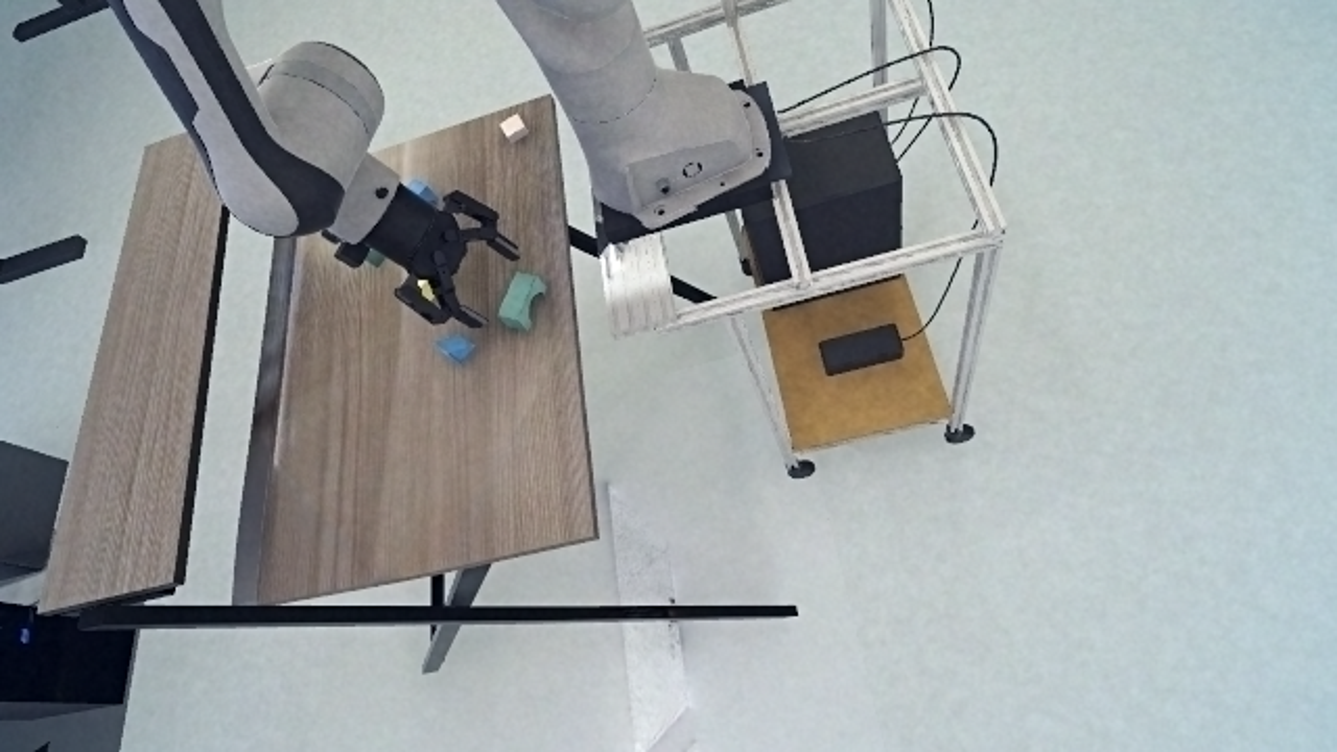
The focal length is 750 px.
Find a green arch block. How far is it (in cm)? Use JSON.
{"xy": [525, 283], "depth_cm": 89.5}
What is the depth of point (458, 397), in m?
0.891
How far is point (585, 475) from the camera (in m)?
0.805
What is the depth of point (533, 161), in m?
1.015
